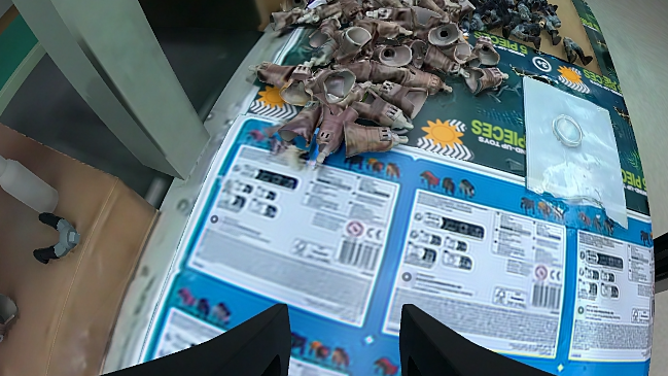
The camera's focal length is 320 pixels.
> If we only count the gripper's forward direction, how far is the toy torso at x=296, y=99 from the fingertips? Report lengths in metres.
0.210m ahead.
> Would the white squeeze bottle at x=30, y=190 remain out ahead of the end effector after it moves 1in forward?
yes
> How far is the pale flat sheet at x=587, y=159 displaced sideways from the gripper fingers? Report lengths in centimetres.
22.6cm to the right, more or less.
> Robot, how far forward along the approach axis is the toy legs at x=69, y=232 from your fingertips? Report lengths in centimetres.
6.5cm.
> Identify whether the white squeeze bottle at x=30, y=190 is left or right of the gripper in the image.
Confirmed: left.
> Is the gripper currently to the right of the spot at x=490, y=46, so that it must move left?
no
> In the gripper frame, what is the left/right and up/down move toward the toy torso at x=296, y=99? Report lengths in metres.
It's 0.047m to the left and 0.062m up.
